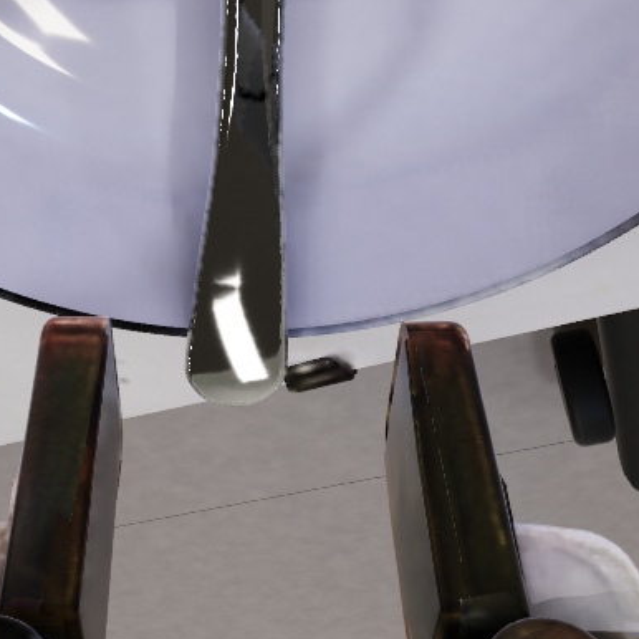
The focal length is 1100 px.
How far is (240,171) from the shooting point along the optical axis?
6.88 inches

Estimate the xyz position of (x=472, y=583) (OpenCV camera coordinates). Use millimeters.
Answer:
(13, 23, 99)

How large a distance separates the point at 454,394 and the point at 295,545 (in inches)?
53.15

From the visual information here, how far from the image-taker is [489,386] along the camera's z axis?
3.926 feet

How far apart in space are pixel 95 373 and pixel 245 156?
6.9cm

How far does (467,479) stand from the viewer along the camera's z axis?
0.107m

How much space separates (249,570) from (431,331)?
1402 millimetres

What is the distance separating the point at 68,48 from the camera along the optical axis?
0.612ft

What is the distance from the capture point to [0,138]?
195 millimetres

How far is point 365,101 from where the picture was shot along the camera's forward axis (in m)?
0.200

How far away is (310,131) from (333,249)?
2.3cm

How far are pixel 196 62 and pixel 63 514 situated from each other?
111mm

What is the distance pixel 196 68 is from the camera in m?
0.192

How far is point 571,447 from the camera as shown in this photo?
1293 mm

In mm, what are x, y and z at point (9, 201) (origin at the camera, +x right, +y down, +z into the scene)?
(-57, -22, 198)

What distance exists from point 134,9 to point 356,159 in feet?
0.166

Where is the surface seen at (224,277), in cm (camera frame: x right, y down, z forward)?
(-1.7, -0.7, 19.4)

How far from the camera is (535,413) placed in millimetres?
1238
